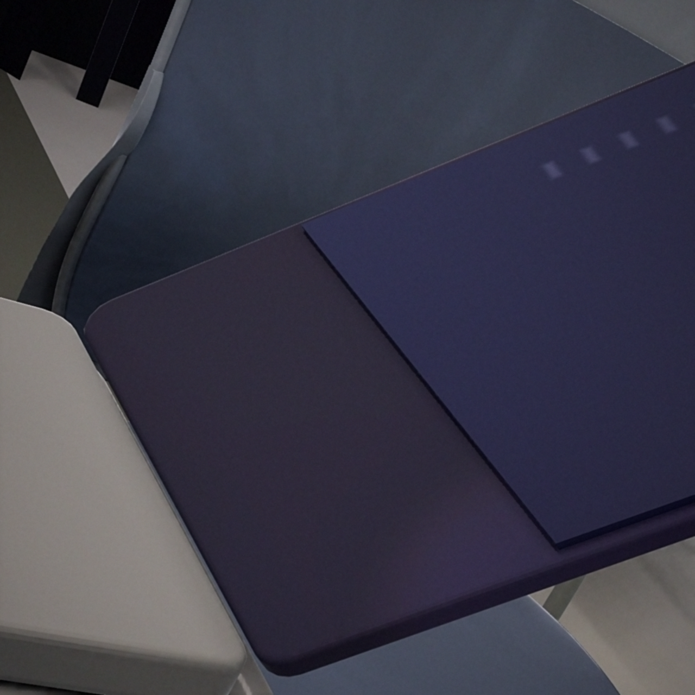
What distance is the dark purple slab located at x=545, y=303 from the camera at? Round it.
Somewhere near 39 centimetres.
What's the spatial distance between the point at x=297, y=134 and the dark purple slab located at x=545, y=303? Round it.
Roughly 93 centimetres in a straight line.
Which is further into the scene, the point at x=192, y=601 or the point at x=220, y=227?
My answer is the point at x=220, y=227.
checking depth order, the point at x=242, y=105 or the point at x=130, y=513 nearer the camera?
That's the point at x=130, y=513.
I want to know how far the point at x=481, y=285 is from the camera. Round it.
40 centimetres, roughly.
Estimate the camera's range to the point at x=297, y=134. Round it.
The camera is 130 centimetres from the point at x=297, y=134.
